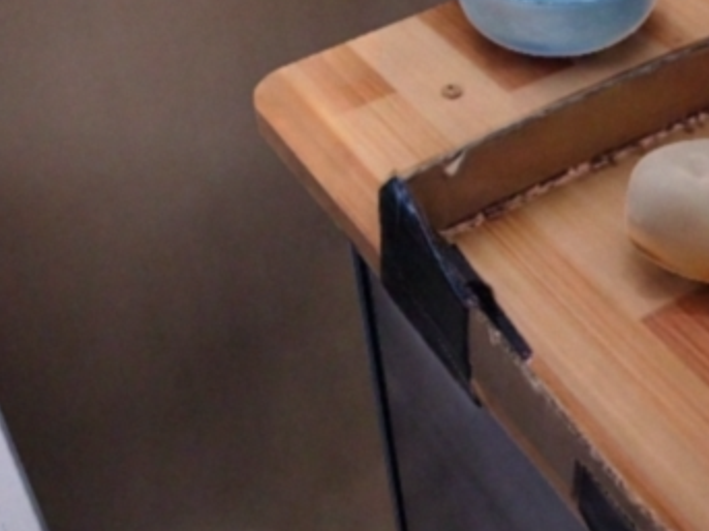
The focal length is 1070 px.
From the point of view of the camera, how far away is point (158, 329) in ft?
1.808

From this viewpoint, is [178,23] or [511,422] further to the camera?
[178,23]

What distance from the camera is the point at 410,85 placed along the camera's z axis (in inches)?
14.89

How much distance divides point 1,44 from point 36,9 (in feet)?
0.065

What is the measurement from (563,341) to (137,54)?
247 millimetres

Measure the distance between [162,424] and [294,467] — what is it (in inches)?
4.61

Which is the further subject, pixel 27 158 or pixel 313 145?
pixel 27 158

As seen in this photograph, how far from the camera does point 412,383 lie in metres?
0.430

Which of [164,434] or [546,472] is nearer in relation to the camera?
[546,472]

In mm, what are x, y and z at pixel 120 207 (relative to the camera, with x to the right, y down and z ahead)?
(-109, -27, 493)

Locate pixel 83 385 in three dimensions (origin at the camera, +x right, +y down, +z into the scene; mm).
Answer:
(-139, 61, 548)

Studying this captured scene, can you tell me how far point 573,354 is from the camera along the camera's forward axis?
0.284 metres

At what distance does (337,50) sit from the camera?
39.9 centimetres

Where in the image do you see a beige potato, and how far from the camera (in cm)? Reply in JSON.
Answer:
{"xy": [683, 207], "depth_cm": 27.2}

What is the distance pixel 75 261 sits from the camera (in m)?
0.498

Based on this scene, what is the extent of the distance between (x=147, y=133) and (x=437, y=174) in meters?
0.205

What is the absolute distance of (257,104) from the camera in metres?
0.380

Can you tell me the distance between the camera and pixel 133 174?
19.13 inches
